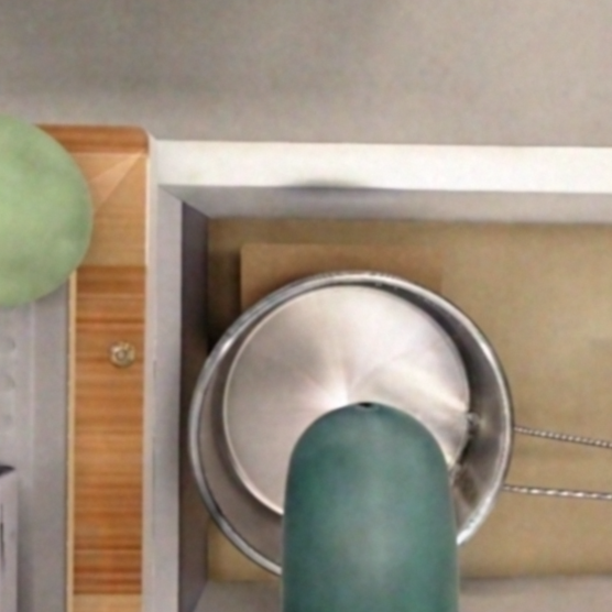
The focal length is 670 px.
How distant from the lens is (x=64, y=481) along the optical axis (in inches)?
6.98

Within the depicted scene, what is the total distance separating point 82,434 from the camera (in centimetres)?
18.3

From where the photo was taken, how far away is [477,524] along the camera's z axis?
0.20 m

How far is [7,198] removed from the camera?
132mm

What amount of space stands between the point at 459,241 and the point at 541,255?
1.35 inches

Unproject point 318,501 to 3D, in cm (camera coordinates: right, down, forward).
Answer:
(0.2, 2.5, 8.4)

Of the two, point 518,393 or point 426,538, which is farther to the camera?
point 518,393

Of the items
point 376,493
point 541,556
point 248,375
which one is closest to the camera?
point 376,493

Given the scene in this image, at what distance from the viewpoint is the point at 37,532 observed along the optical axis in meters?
0.17

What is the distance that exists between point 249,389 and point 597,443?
4.47 inches

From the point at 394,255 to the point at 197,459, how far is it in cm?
9.1

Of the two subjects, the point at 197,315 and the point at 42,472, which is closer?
the point at 42,472

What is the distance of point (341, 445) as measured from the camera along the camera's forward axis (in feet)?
0.28

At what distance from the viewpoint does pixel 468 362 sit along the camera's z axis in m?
0.23

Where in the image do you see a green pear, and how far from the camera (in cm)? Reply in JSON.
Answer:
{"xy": [14, 207], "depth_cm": 13.2}

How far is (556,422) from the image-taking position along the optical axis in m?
0.27

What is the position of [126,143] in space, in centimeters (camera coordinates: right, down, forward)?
(-4.8, -4.3, 18.1)
